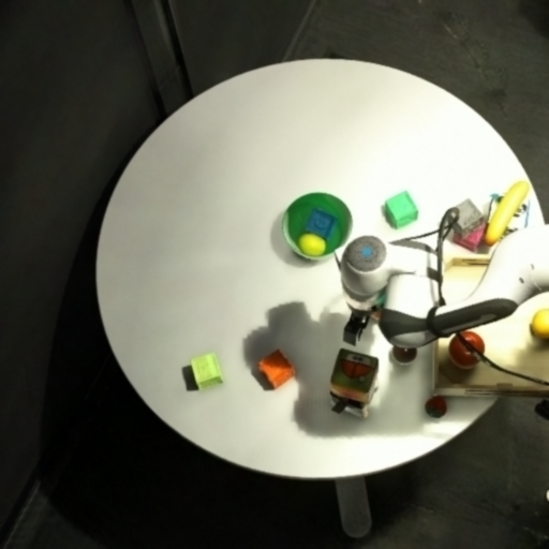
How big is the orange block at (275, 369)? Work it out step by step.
Physical size ≈ 6.1 cm
Edges: (265, 377), (288, 360)
Apparent size = sqrt((288 - 265)^2 + (377 - 360)^2) = 29 px
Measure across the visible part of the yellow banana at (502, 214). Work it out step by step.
Physical size ≈ 16.7 cm
Edges: (485, 243), (524, 180)
Apparent size = sqrt((524 - 485)^2 + (243 - 180)^2) = 74 px
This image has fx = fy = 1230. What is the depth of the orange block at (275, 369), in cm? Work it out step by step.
Distance from the camera = focal length * physical size / apparent size = 1230 * 6.1 / 29 = 258.7 cm
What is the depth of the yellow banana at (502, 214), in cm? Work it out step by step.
Distance from the camera = focal length * physical size / apparent size = 1230 * 16.7 / 74 = 277.6 cm
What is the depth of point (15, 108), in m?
2.356
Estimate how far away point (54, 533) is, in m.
3.268
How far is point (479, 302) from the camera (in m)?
2.018
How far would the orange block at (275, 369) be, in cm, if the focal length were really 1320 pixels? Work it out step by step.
Distance from the camera = focal length * physical size / apparent size = 1320 * 6.1 / 29 = 277.7 cm
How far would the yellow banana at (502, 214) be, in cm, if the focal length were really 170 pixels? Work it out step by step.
Distance from the camera = focal length * physical size / apparent size = 170 * 16.7 / 74 = 38.4 cm
